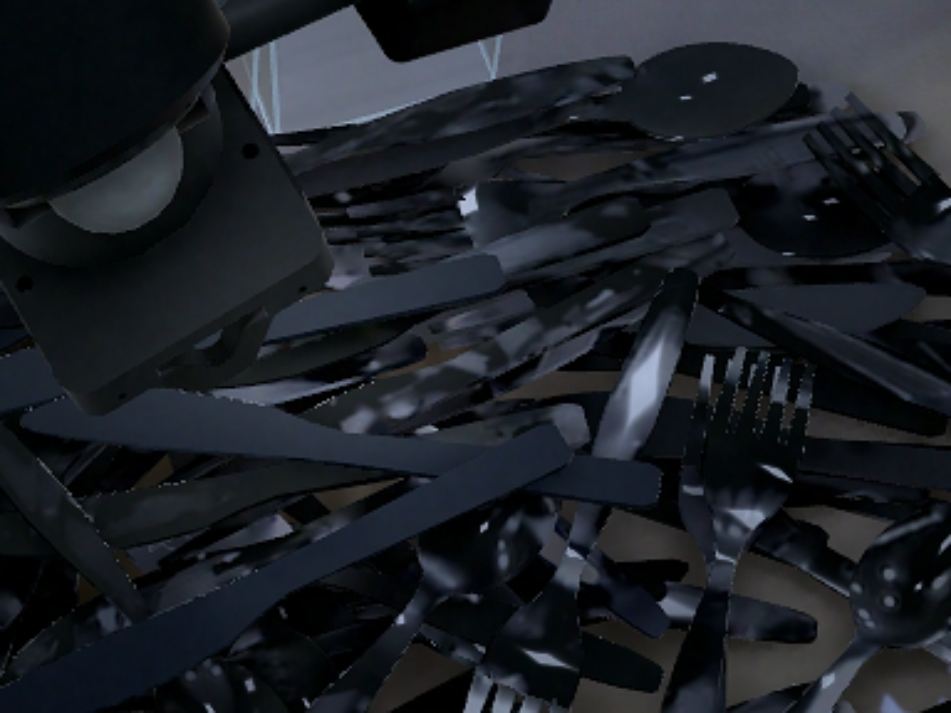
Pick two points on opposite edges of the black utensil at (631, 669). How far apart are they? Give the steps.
Actual span ≈ 2.2 cm
Edges: (585, 654), (663, 680)
Span in pixels = sqrt((663 - 585)^2 + (680 - 654)^2) = 82 px
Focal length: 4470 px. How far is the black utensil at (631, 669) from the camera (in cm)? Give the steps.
Depth = focal length * actual span / span in pixels = 4470 * 2.2 / 82 = 119.9 cm
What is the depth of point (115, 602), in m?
1.164
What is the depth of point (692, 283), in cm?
122.0
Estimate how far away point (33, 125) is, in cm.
79.8
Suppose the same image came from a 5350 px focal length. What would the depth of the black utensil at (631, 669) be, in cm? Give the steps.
Depth = focal length * actual span / span in pixels = 5350 * 2.2 / 82 = 143.5 cm
